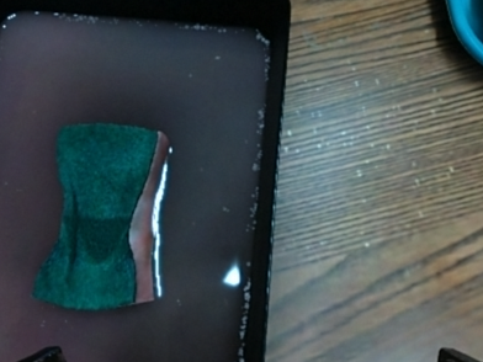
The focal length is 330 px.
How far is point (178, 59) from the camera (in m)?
0.199
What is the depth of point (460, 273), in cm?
18.4
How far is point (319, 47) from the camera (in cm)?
20.9
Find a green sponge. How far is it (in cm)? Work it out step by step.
Pixel: (129, 172)
Edge pixels: (91, 310), (109, 124)
Size in the image = sqrt((109 - 91)^2 + (310 - 124)^2) = 187 px
True size: about 9.3 cm
Distance from the camera = focal length * true size / size in the image = 330 * 9.3 / 187 = 16.4 cm
